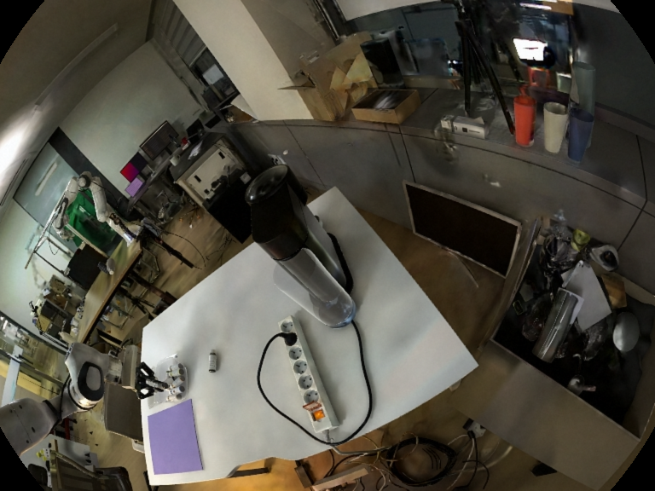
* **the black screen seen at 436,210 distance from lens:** 117.3 cm
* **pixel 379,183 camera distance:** 147.8 cm
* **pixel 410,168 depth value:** 115.6 cm
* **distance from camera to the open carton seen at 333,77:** 116.0 cm
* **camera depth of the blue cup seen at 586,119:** 41.0 cm
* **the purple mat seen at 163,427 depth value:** 65.6 cm
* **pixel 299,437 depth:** 50.2 cm
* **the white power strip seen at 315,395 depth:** 53.5 cm
